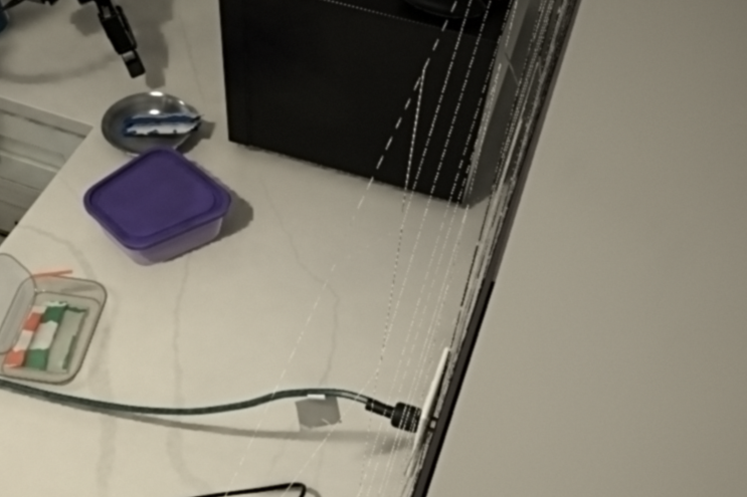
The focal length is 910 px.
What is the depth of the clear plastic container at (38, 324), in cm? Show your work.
Real size ≈ 13.7 cm
Edges: (8, 378), (48, 272)
Size in pixels = √((48 − 8)² + (378 − 272)²) = 113 px
Depth = focal length × real size ÷ size in pixels = 910 × 13.7 ÷ 113 = 110.3 cm
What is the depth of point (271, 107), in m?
1.288
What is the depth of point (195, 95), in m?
1.461
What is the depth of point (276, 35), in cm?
118.5
